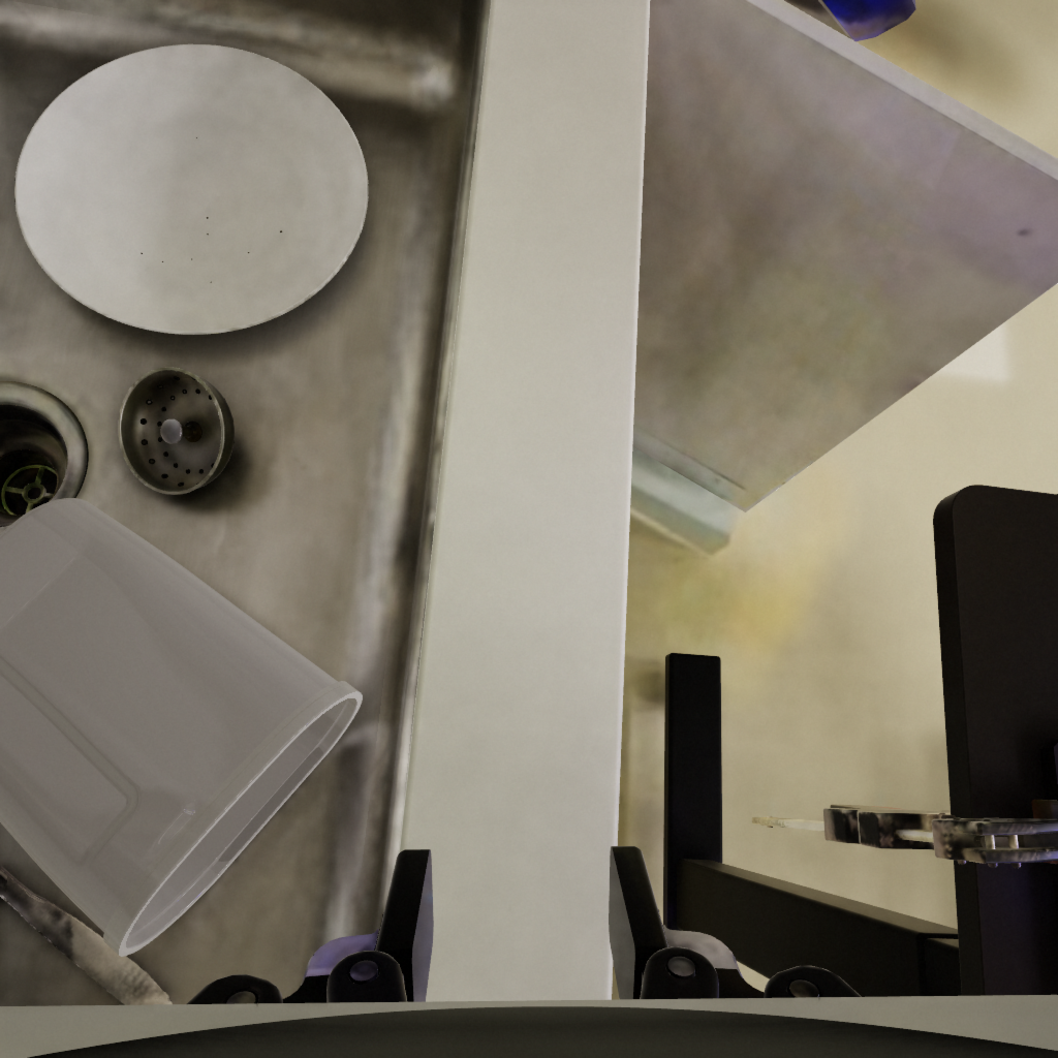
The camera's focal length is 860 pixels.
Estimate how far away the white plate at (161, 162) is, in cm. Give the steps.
Real size ≈ 23.6 cm
Edge pixels: (14, 189), (368, 189)
Apparent size = 368 − 14 = 354 px
Distance = focal length × real size / apparent size = 860 × 23.6 / 354 = 57.3 cm
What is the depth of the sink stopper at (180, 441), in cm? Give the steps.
Real size ≈ 8.1 cm
Edge pixels: (147, 373), (203, 486)
Apparent size = √((203 − 147)² + (486 − 373)²) = 126 px
Distance = focal length × real size / apparent size = 860 × 8.1 / 126 = 55.3 cm
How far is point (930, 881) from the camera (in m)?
1.270
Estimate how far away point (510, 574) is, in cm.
42.9
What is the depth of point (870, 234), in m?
0.731
